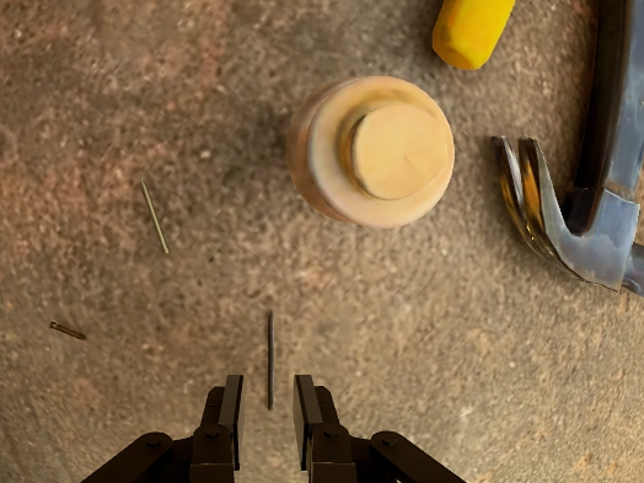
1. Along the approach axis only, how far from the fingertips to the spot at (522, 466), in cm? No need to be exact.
Approximately 3 centimeters.
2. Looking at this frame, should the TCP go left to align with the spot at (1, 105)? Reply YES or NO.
YES.
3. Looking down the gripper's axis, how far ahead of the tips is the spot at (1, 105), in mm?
Approximately 32 millimeters.
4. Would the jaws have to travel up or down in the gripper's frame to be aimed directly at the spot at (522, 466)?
Down.
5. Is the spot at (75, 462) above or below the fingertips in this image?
Below.
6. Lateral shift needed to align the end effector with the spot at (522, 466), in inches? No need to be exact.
6 inches to the right.
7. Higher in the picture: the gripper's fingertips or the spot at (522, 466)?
The gripper's fingertips.
